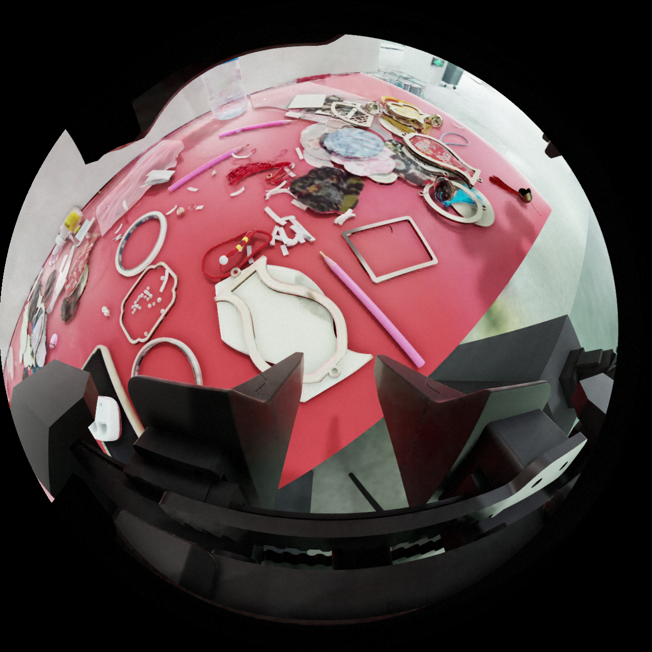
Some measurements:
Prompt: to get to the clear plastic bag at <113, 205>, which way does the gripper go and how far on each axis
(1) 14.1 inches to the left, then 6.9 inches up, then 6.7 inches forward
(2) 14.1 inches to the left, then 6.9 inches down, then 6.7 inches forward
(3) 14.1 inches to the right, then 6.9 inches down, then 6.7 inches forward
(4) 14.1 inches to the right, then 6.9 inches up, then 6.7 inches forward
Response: 1

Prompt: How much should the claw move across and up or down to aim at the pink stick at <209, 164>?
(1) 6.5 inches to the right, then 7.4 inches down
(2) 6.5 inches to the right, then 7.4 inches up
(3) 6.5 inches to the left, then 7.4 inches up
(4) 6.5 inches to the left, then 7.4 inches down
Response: 3

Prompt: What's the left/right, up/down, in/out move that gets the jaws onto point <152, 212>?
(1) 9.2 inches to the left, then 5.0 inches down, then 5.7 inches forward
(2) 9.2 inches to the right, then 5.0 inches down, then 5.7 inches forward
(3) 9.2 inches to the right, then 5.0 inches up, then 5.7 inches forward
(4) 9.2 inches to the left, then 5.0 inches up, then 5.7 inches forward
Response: 4

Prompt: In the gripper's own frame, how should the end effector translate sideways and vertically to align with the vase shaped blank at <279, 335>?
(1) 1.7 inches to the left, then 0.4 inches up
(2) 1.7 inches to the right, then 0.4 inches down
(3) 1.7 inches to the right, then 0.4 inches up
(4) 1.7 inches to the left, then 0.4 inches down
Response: 4

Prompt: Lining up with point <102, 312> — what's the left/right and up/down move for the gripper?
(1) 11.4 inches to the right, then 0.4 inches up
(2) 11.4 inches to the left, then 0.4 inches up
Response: 2

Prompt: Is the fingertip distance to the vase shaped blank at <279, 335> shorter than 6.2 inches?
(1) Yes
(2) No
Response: 1

